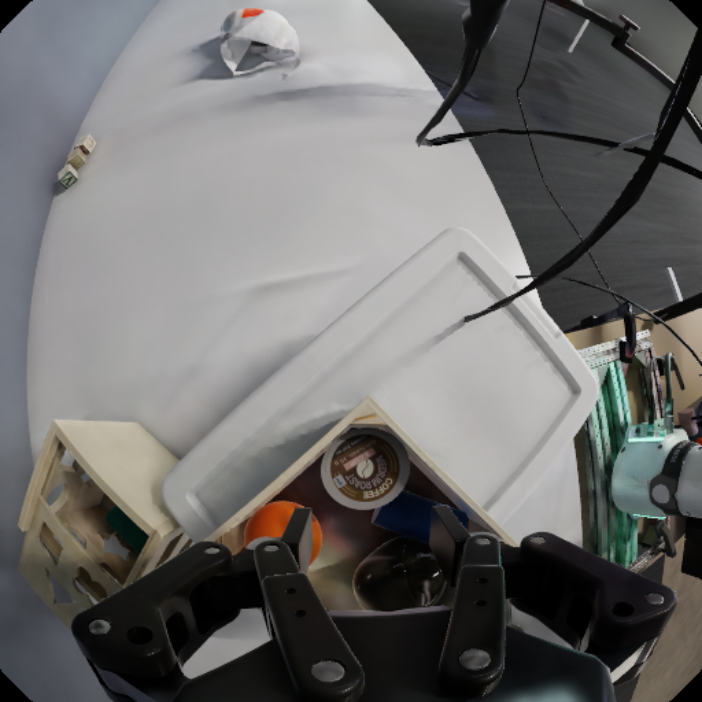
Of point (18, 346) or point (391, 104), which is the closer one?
point (18, 346)

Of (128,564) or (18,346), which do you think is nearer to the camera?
(128,564)

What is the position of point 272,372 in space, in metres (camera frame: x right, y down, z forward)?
(-0.086, 0.023, 0.349)

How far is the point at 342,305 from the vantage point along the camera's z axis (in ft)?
1.207

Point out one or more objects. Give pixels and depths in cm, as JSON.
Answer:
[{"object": "coffee pod", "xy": [361, 464], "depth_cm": 17.4}, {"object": "white packaging", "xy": [268, 37], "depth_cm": 40.1}, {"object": "wooden shape sorter lid", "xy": [67, 575], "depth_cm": 17.0}]

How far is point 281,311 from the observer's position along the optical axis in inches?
14.29

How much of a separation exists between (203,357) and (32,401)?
0.319 m

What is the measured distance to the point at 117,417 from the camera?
327 mm

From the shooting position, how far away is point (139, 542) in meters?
0.268

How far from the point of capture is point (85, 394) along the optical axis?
329mm

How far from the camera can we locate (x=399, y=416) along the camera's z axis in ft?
0.744

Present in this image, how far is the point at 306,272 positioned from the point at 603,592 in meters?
0.379

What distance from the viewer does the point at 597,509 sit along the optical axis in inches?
16.72

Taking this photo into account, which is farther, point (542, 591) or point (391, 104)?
point (391, 104)

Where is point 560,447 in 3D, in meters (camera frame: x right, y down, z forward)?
(0.168, 0.078, 0.218)

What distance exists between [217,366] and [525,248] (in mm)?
1797

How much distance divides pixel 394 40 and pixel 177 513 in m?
0.925

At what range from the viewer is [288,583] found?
0.209ft
